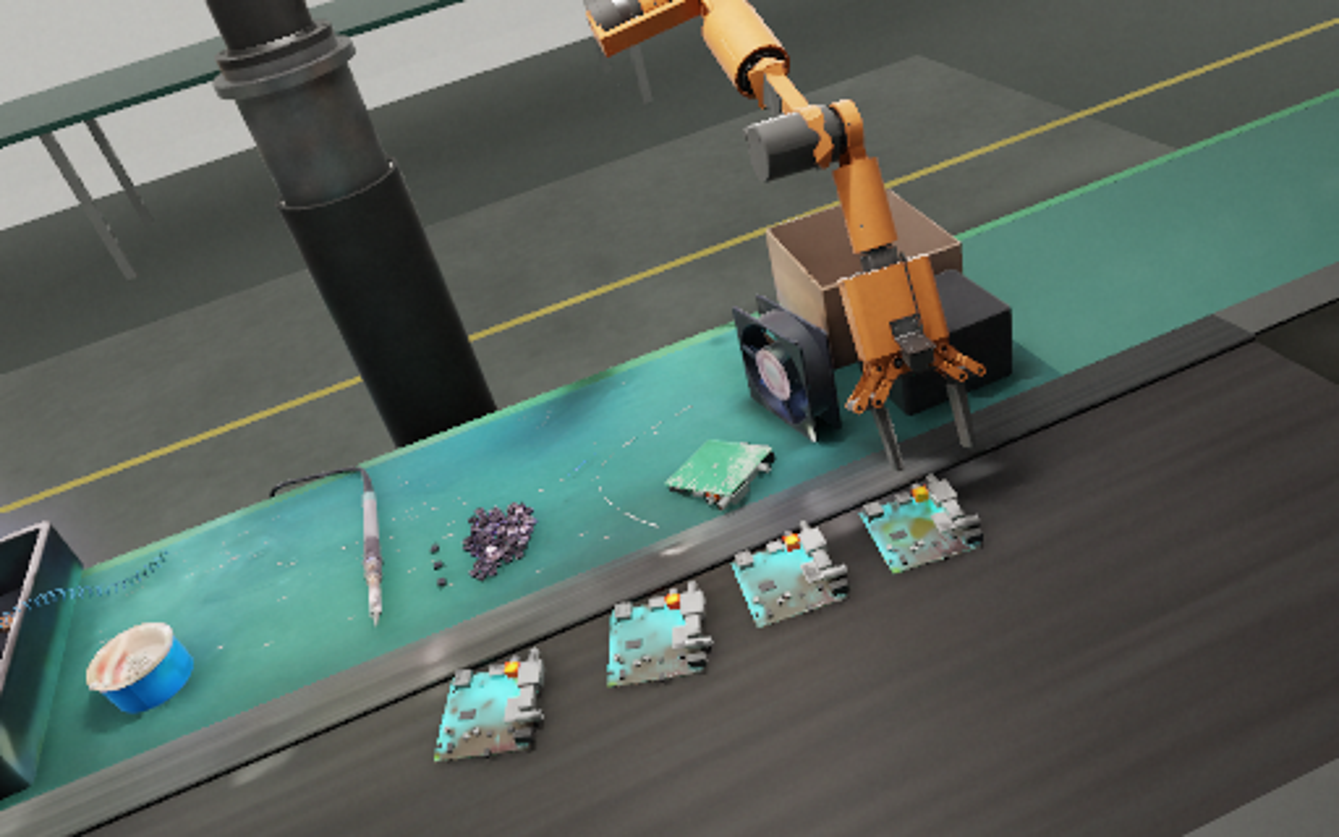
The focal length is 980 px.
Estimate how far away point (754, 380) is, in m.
1.175
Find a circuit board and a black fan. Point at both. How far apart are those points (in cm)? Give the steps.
Circuit board: pixel (929, 521), depth: about 97.0 cm
Black fan: pixel (804, 364), depth: about 103.9 cm
Gap across the image: about 19.7 cm
Depth gap = 103.9 - 97.0 = 6.9 cm
Distance = sqrt(gap across the image^2 + depth gap^2) = sqrt(19.7^2 + 6.9^2) = 20.9 cm
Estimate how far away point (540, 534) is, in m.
1.084
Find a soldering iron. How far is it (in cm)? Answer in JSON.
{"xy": [372, 532], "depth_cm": 112.7}
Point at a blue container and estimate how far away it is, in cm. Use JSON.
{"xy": [139, 678], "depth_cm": 97.5}
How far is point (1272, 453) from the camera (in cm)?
94.4
